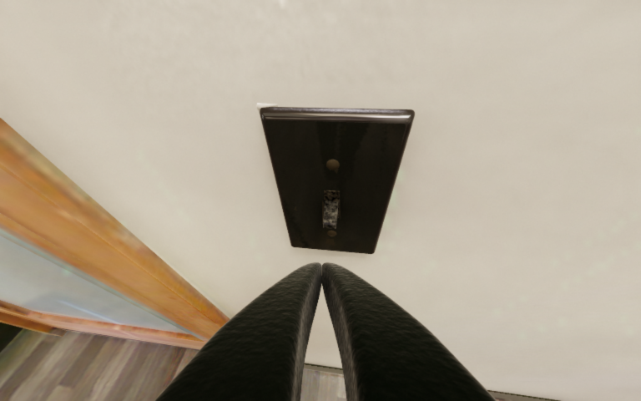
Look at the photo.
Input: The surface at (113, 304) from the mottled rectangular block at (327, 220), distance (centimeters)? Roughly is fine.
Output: Just about 66 cm.
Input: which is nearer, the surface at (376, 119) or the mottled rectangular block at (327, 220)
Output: It looks like the surface at (376, 119) is nearer.
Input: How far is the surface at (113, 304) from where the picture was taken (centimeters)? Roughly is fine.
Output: About 50 cm from the camera.
